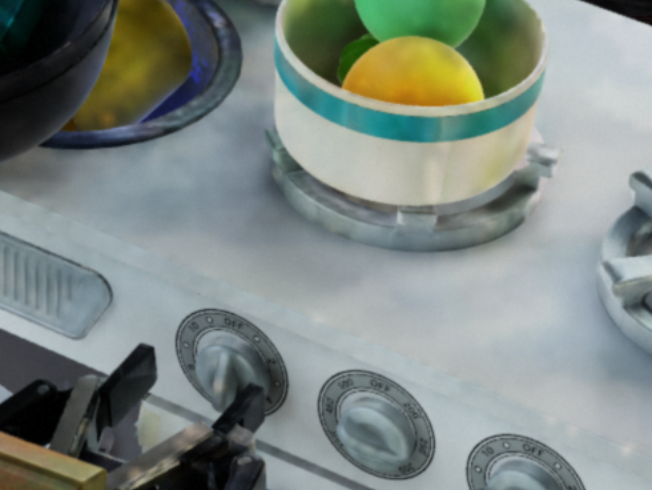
**Question:** Need depth of point (201, 117) from the camera.
**Answer:** About 1.254 metres.

**Question:** Need depth of point (216, 246) from the camera.
**Answer:** About 1.178 metres.

**Question:** Need depth of point (7, 348) from the camera.
**Answer:** About 1.513 metres.

**Question:** Need depth of point (24, 129) from the camera.
**Answer:** About 1.163 metres.

**Question:** Need depth of point (471, 152) from the camera.
**Answer:** About 1.149 metres.

**Question:** Need depth of point (441, 384) from the camera.
**Answer:** About 1.126 metres.

**Question:** What is the Euclidean distance between point (333, 324) and point (24, 129)?
**Answer:** About 0.163 metres.

